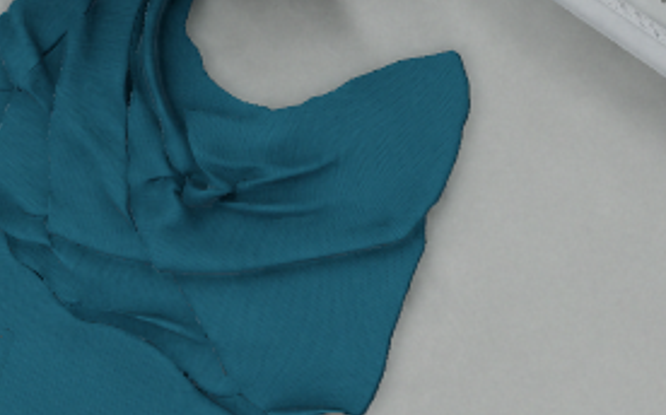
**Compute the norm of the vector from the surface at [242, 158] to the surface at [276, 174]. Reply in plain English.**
24 mm or so.

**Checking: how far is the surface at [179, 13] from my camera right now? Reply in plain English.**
Roughly 764 mm.

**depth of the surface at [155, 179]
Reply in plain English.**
The camera is 769 mm from the surface at [155, 179].

